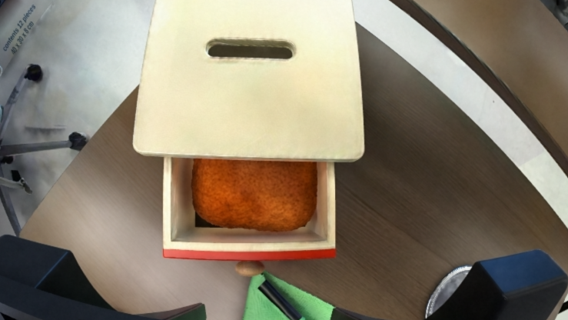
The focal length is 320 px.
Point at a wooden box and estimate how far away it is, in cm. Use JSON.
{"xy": [269, 26], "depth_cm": 21.3}
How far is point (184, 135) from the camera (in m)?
0.194
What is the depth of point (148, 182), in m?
0.294
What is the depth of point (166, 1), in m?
0.216
